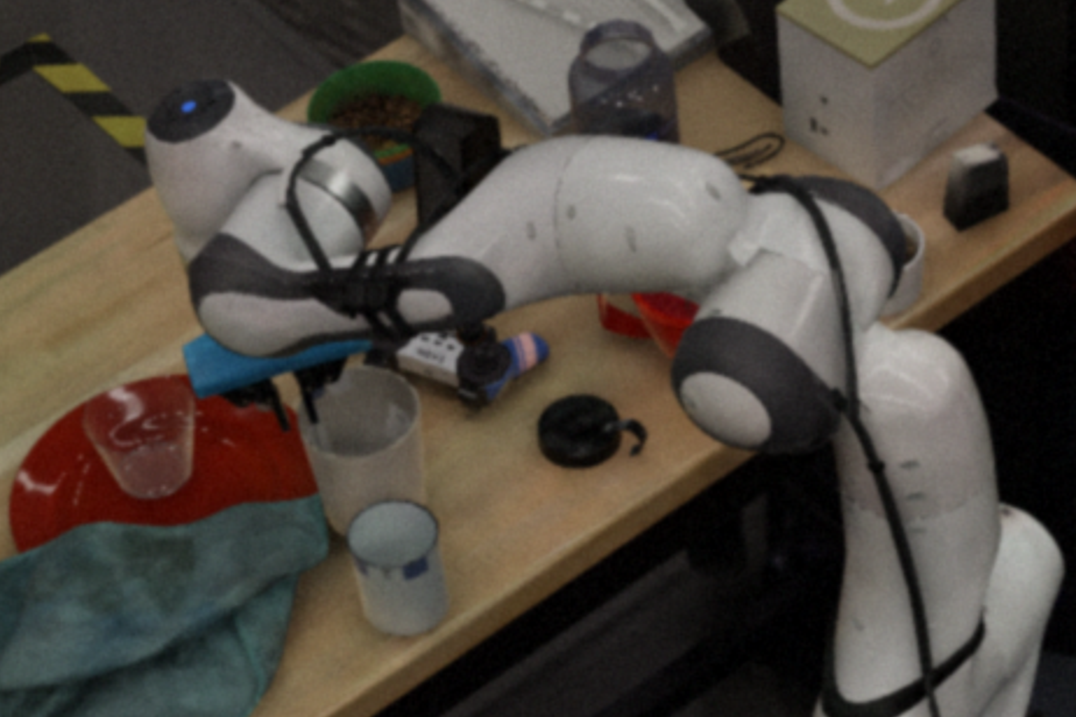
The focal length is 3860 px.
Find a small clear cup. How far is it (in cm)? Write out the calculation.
Pixel: (138, 469)
Edge pixels: (138, 372), (138, 497)
Size in the image = 497 - 372 = 125 px
Actual size ≈ 10.3 cm
Distance from the camera = focal length × actual size / size in the image = 3860 × 10.3 / 125 = 318.1 cm
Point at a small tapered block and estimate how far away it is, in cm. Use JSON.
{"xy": [967, 175], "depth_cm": 329.0}
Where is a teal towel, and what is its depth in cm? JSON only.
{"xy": [152, 648], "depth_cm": 303.4}
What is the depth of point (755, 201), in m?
2.65
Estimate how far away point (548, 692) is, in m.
4.29
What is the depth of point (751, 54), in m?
3.47
